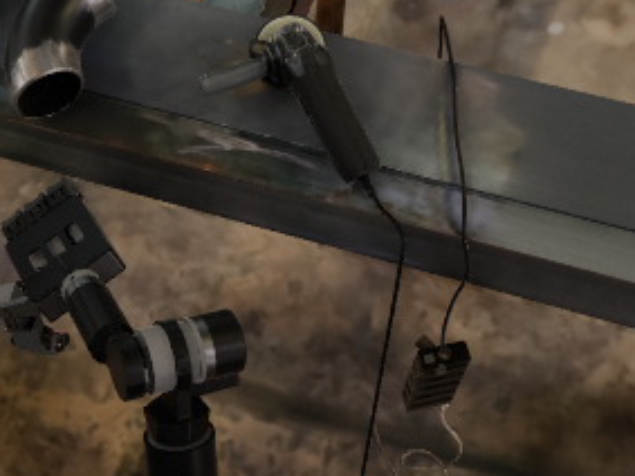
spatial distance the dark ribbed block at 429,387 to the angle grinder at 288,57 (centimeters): 70
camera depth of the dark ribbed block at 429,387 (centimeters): 231
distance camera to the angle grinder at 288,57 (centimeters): 189
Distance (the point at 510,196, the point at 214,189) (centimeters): 47
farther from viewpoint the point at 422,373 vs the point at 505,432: point at 505,432
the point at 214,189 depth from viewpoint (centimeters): 208
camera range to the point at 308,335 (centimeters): 311
